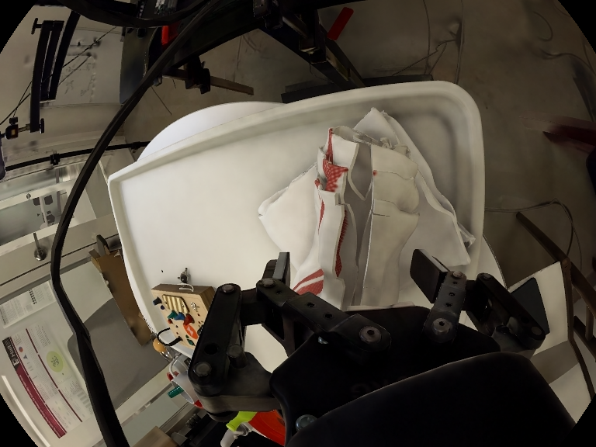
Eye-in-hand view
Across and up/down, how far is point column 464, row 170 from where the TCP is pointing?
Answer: Move 3.8 inches to the right and 2.6 inches up.
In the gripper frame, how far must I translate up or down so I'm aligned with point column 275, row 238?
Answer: For the arm to point straight at point column 275, row 238, its up/down shift in the gripper frame is 0.6 inches down.
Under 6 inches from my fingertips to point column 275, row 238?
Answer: Yes.
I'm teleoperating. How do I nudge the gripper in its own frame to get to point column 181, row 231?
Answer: The fingertips will meet point column 181, row 231 after a gripper-frame move of 9.2 inches to the left, 1.9 inches down and 7.0 inches forward.
